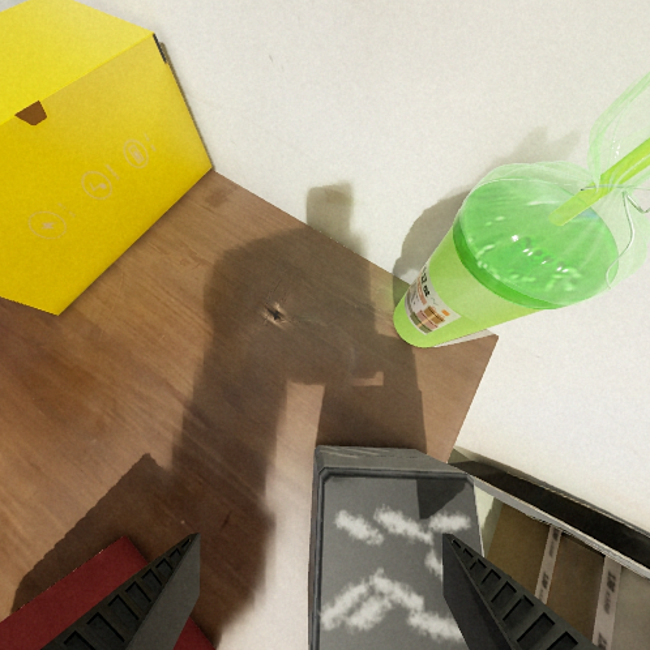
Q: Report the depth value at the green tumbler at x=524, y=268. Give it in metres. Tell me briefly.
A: It's roughly 0.103 m from the lens.
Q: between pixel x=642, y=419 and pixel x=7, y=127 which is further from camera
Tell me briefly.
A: Pixel x=642, y=419 lies farther out.
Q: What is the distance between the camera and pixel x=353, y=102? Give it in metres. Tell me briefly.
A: Roughly 0.165 m from the viewpoint.
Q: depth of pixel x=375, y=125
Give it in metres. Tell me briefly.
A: About 0.169 m.
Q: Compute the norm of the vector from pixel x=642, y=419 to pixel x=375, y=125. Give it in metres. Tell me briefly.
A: approx 0.404 m
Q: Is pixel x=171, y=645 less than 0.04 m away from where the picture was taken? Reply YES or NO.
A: NO
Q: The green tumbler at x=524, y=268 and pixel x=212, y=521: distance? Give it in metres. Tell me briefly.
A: Estimated: 0.282 m.
